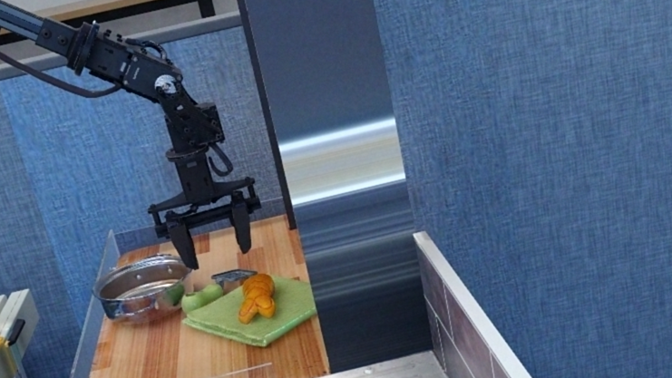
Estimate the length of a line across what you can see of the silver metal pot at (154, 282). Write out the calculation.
True size ~ 9.2 cm
Edges: (102, 307), (191, 272)
Size in pixels = sqrt((191 - 102)**2 + (307 - 272)**2) = 96 px
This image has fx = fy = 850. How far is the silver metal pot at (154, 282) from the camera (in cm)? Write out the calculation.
Depth = focal length * true size / size in pixels = 850 * 9.2 / 96 = 81.5 cm
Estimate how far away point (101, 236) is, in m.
1.089
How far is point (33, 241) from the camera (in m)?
1.080
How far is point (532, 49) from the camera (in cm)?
108.1
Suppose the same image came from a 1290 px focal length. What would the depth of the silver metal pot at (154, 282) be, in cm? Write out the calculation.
Depth = focal length * true size / size in pixels = 1290 * 9.2 / 96 = 123.6 cm
